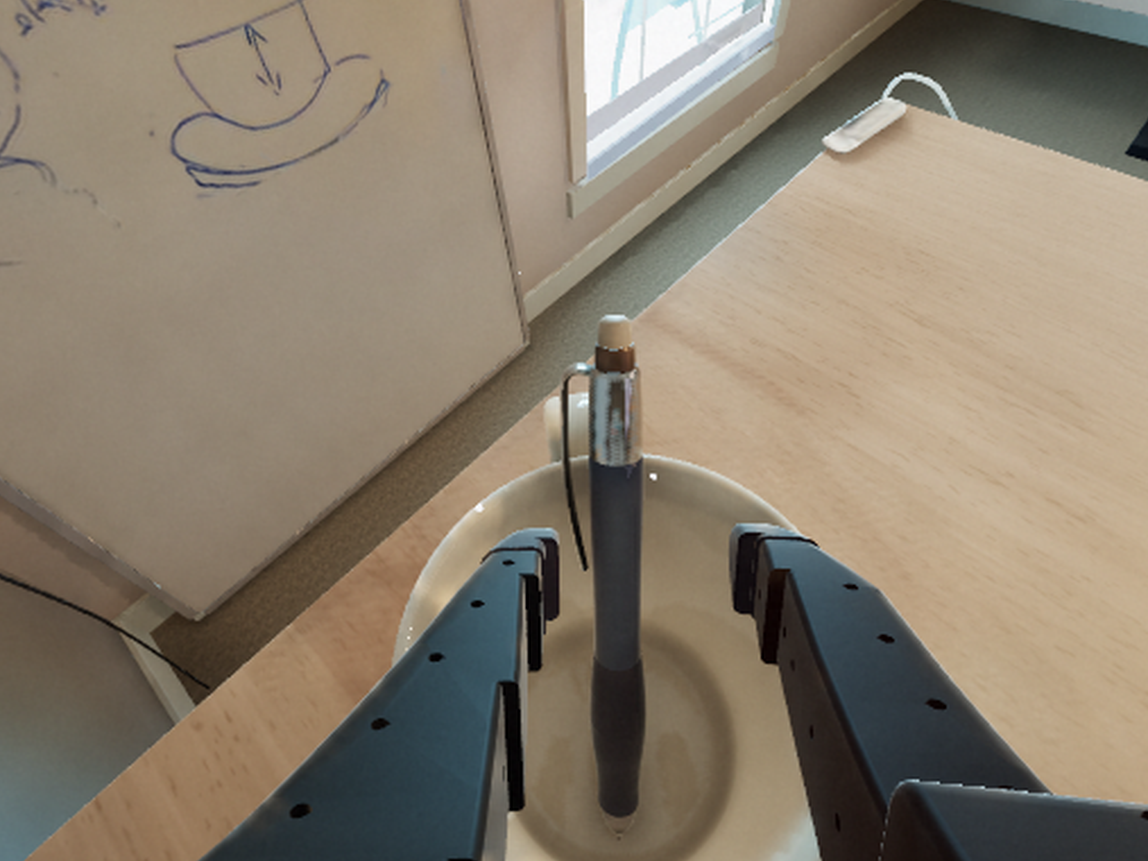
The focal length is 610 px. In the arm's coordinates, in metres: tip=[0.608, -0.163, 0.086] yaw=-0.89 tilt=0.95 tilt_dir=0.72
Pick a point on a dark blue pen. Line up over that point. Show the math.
Dark blue pen: at (621, 678)
Going straight down, the gripper lands at: (630, 614)
Error right in the picture ≈ -0.003 m
Error up in the picture ≈ -0.010 m
Picture right, in the arm's axes = (cos(yaw), sin(yaw)) = (cos(-0.89), sin(-0.89)) = (0.629, -0.777)
Picture up, in the arm's axes = (-sin(yaw), cos(yaw)) = (0.777, 0.629)
Move = error right * picture right + error up * picture up = -0.003 * (0.629, -0.777) + (-0.010) * (0.777, 0.629) = (-0.010, -0.004) m
Target = tip + move = (0.608, -0.163) + (-0.010, -0.004) = (0.598, -0.167) m
Distance to move = sqrt((-0.010)^2 + (-0.004)^2) = 0.011 m
Lined up already (within 0.02 m)? 0.011 < 0.02, so yes
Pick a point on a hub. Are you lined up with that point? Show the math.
Hub: at (866, 128)
Going straight down, the gripper lands at: (630, 614)
Error right in the picture ≈ 0.160 m
Error up in the picture ≈ 0.298 m
Picture right, in the arm's axes = (cos(yaw), sin(yaw)) = (cos(-0.89), sin(-0.89)) = (0.629, -0.777)
Picture up, in the arm's axes = (-sin(yaw), cos(yaw)) = (0.777, 0.629)
Move = error right * picture right + error up * picture up = 0.160 * (0.629, -0.777) + 0.298 * (0.777, 0.629) = (0.332, 0.063) m
Target = tip + move = (0.608, -0.163) + (0.332, 0.063) = (0.940, -0.100) m
Distance to move = sqrt(0.332^2 + 0.063^2) = 0.338 m
Lined up (within 0.02 m)? 0.338 >= 0.02, so no
